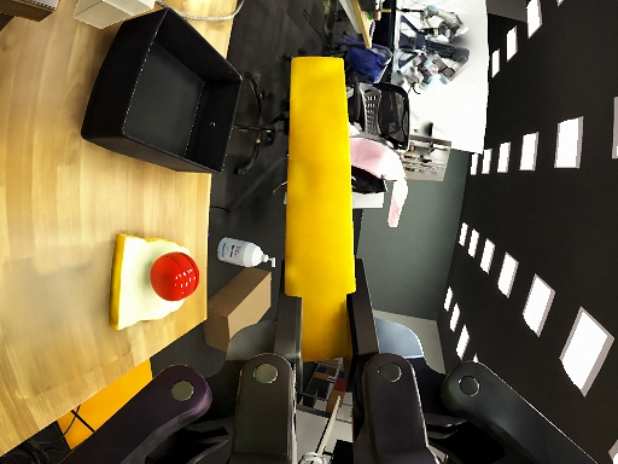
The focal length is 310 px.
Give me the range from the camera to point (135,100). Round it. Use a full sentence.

The distance between the camera and point (135,100) comes out to 11in.

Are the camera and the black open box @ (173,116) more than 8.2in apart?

Yes.

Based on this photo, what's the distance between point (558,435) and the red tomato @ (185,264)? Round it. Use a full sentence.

Going straight from point (558,435) to the red tomato @ (185,264) covers 14in.

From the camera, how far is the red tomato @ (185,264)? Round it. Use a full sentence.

In camera coordinates, the red tomato @ (185,264) has a depth of 13in.

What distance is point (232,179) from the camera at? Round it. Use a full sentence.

The camera is separated from point (232,179) by 73in.

